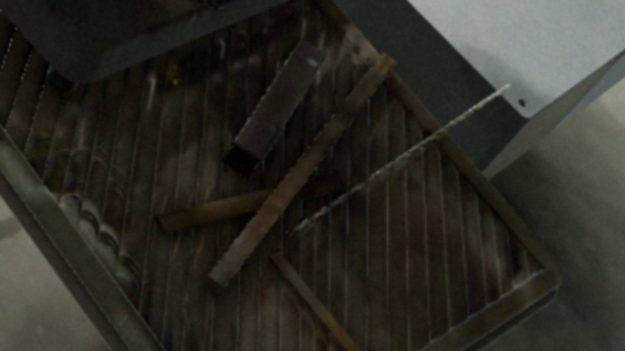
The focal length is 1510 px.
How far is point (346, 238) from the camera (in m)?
1.286
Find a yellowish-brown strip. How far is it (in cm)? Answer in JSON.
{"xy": [237, 206], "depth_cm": 124.3}
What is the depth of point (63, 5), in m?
1.196
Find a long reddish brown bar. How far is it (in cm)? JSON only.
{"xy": [265, 135], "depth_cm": 128.2}
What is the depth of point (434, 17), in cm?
181.1
